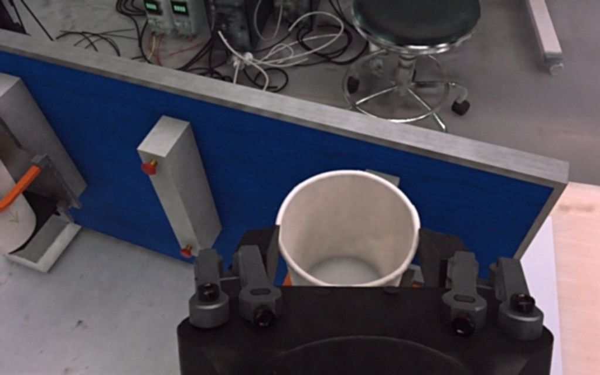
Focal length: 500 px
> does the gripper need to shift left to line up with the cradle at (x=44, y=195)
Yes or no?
Yes.
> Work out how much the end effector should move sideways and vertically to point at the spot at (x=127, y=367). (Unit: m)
Left by 0.210 m, down by 0.218 m.
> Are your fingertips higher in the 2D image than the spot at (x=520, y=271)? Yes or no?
Yes.
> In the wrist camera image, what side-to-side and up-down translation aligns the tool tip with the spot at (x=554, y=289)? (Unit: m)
Right by 0.233 m, down by 0.157 m.
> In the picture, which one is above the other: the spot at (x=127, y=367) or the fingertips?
The fingertips.
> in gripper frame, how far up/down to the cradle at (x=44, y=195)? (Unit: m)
Down by 0.037 m.
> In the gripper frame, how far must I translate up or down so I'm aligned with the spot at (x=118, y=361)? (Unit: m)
Down by 0.215 m.
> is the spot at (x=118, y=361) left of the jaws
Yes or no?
Yes.
